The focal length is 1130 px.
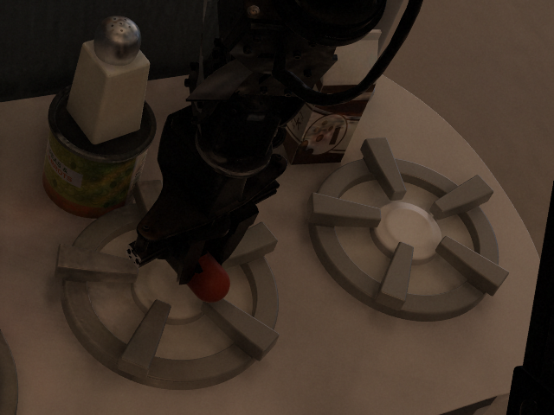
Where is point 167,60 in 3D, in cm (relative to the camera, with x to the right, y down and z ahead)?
(-7.6, -10.2, 78.7)

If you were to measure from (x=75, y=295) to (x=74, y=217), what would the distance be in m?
0.065

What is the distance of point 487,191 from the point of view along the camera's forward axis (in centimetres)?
77.7

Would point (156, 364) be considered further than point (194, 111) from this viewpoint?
Yes

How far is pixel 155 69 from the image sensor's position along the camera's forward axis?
790mm

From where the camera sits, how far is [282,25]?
0.452 metres

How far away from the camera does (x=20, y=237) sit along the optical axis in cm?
68.3

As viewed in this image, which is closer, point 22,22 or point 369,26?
point 369,26

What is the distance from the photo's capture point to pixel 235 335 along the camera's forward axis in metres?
0.656

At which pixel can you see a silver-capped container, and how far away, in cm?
(115,79), 63.2 cm

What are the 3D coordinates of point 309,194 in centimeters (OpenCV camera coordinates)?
(2.2, -0.8, 76.5)

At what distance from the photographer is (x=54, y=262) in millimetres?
678

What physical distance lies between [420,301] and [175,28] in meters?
0.245

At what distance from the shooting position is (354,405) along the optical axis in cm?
66.8

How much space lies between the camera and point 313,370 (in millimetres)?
677

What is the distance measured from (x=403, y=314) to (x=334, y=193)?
0.098 metres

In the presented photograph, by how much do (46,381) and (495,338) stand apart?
0.940ft

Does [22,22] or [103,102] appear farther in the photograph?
[22,22]
